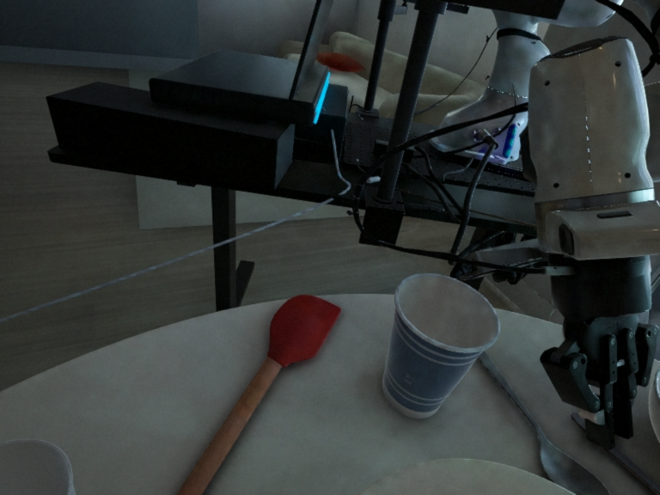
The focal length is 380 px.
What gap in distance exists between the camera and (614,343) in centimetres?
33.1

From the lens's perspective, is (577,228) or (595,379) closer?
(577,228)

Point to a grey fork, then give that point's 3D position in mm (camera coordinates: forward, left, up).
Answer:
(652, 486), at (325, -275, -204)

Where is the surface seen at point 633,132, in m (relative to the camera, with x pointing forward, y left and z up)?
(0.296, -0.236, 0.089)

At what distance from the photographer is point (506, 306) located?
1749mm

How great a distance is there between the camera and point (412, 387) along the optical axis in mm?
330

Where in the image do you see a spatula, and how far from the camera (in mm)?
(317, 316), 438 mm

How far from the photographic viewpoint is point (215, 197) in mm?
1026

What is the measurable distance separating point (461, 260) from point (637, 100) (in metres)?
0.181

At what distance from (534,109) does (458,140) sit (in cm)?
57.8

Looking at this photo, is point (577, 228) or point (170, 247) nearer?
point (577, 228)

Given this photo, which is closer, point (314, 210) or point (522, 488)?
point (522, 488)

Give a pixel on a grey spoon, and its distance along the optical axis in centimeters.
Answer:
[559, 461], 33.9 centimeters

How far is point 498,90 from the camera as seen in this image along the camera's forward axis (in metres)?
0.840

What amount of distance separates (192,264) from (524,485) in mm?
1624

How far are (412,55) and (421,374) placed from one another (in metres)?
0.460

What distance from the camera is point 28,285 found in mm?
1424

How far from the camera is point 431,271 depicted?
188.1 cm

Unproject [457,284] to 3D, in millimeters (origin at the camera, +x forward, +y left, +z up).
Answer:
(351, -117, -34)

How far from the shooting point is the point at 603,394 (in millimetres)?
334
